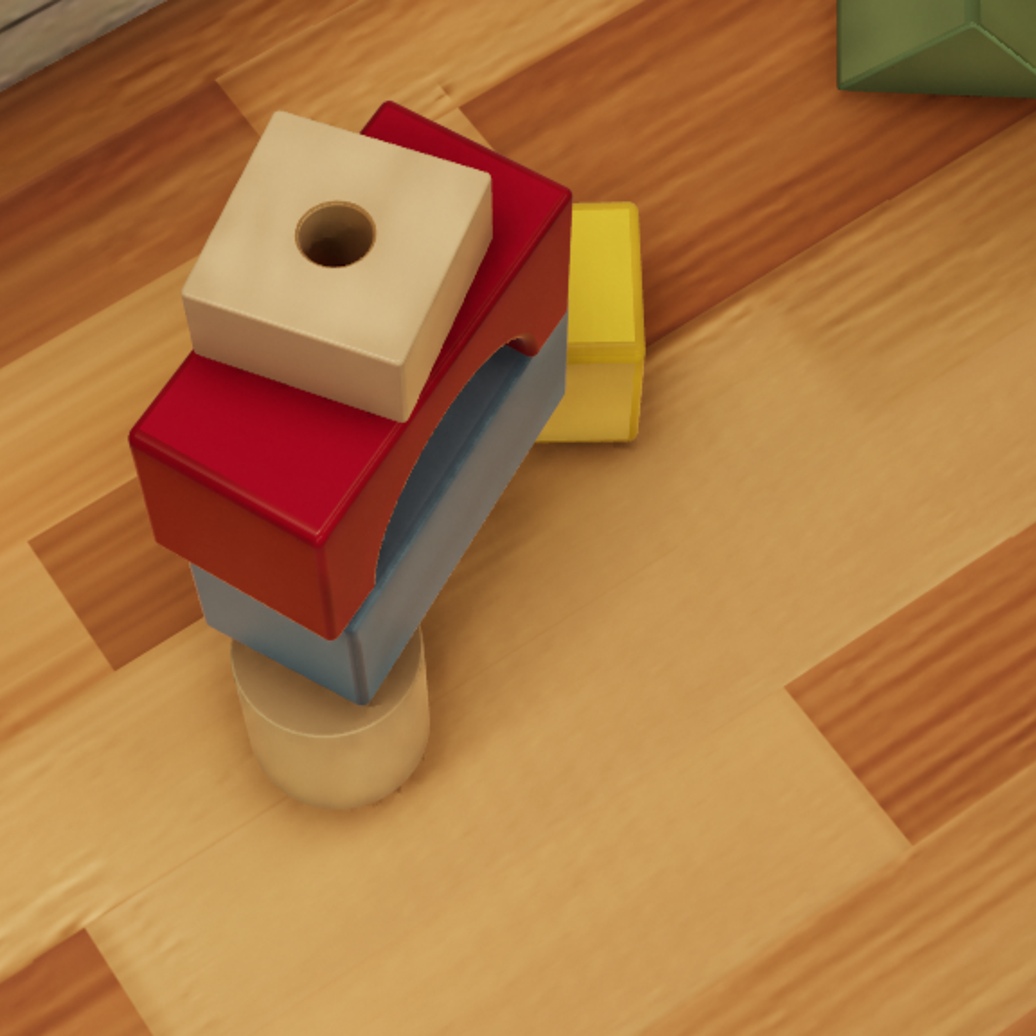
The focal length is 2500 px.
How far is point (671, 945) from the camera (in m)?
0.37
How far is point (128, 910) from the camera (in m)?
0.37
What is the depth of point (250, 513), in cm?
30.4
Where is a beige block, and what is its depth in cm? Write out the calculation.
Pixel: (308, 222)
Opposite edges: (294, 387), (379, 140)
Apparent size = sqrt((379 - 294)^2 + (387 - 140)^2) = 261 px
Actual size ≈ 3.2 cm
Distance from the camera = focal length * actual size / apparent size = 2500 * 3.2 / 261 = 30.7 cm
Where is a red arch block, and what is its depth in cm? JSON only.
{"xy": [279, 486], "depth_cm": 30.4}
